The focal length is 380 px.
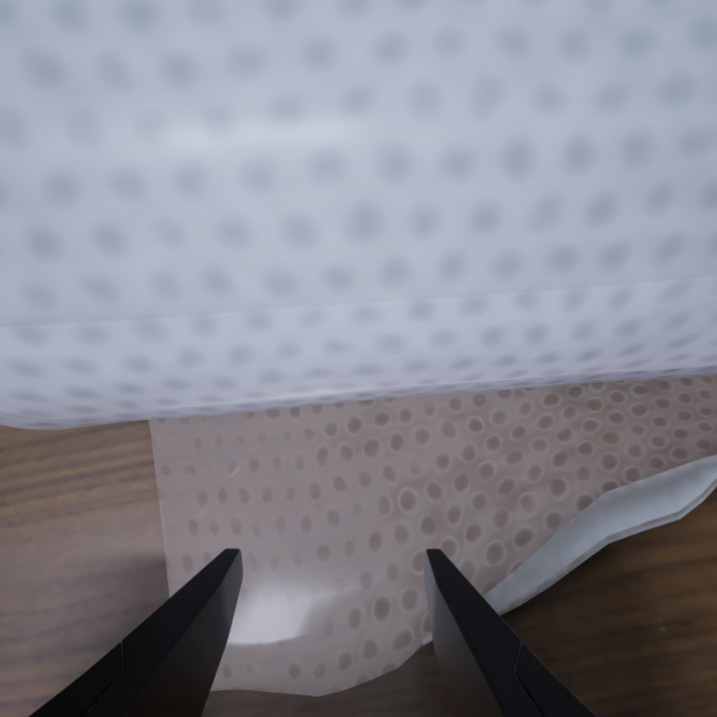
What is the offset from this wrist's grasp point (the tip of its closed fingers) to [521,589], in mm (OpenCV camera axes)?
(58, 14, 11)

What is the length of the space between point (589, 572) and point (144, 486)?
16.5 centimetres

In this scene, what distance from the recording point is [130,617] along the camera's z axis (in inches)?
5.05

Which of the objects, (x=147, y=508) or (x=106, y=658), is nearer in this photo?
(x=106, y=658)

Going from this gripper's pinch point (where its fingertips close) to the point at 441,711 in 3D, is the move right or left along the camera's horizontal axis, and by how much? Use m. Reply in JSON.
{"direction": "right", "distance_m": 0.033}

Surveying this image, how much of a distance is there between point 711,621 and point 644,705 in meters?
0.036

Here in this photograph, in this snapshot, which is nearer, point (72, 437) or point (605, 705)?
point (605, 705)

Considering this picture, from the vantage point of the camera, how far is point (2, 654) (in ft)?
0.408

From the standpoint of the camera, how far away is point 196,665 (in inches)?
3.20

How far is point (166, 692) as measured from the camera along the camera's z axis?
0.071 metres

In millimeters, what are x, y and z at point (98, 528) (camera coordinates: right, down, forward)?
(-95, 63, 139)

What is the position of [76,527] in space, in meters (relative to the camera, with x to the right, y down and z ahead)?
(-0.104, 0.062, 0.140)

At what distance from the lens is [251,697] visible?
12.0 centimetres

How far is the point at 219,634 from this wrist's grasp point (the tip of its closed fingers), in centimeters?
3.2

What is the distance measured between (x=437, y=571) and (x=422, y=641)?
41mm

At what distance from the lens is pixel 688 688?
12.0 cm

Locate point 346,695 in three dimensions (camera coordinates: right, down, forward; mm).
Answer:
(-4, 106, 120)

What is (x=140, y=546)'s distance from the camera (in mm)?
137

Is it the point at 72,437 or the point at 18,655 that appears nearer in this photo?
the point at 18,655

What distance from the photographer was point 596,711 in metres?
0.118

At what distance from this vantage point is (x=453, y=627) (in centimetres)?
8.1

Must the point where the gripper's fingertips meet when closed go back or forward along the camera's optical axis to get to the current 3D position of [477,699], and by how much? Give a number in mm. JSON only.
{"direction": "back", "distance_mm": 39}

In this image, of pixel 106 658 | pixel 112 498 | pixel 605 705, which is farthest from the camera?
pixel 112 498

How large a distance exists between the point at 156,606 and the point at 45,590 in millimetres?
40

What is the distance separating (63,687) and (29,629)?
22mm

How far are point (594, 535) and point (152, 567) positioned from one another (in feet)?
0.498

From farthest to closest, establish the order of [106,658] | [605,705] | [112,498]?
[112,498]
[605,705]
[106,658]
